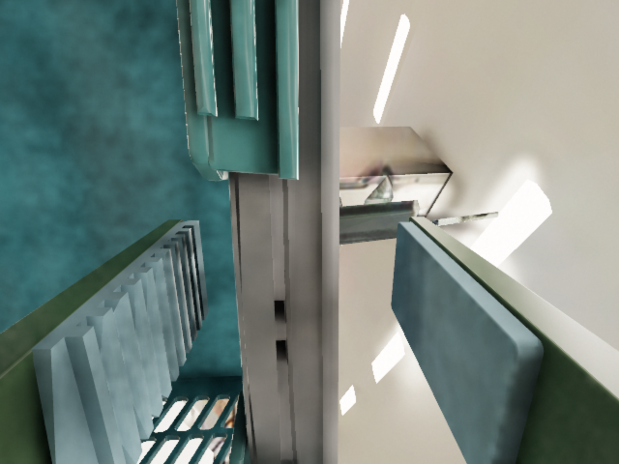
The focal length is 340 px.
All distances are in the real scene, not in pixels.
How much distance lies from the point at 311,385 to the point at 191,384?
0.20 metres

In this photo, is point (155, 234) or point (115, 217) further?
point (115, 217)

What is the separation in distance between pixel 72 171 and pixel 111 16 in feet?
0.26

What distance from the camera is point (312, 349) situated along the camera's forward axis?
54 mm

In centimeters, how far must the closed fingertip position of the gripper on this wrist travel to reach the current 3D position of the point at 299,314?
2.9

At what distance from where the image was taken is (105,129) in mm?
175

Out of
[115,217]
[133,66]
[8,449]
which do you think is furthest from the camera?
[115,217]

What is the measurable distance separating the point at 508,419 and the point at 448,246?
2.9cm

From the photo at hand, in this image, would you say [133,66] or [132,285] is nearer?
[132,285]

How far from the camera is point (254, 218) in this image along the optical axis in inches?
1.87

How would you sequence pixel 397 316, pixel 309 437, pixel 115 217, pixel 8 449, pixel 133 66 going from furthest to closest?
pixel 115 217
pixel 133 66
pixel 397 316
pixel 309 437
pixel 8 449

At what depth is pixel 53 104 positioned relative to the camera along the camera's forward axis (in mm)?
169

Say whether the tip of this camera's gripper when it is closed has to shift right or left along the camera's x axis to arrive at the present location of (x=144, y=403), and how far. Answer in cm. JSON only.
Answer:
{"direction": "left", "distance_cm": 2.2}

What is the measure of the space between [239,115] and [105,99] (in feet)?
0.57

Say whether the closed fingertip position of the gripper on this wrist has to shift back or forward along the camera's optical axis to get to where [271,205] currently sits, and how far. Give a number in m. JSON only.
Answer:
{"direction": "back", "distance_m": 0.034}

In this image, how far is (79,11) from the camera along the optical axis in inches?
6.25

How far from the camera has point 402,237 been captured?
0.246 feet

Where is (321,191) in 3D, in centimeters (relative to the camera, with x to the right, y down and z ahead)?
(0.2, -0.6, 4.7)

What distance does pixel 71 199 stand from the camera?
7.21 inches

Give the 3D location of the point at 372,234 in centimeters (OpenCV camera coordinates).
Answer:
(36.4, 1.3, 197.0)

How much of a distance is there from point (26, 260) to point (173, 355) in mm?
187

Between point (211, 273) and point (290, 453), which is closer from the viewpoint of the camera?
point (290, 453)

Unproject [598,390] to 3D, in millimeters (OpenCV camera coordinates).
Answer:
(25, 14, 30)

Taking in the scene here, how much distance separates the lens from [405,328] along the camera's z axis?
7.4 cm

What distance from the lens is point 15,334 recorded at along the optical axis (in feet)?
0.12

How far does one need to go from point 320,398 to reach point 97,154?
0.593ft

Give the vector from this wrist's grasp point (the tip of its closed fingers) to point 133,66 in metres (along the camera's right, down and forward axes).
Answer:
(-0.085, -0.092, 0.087)
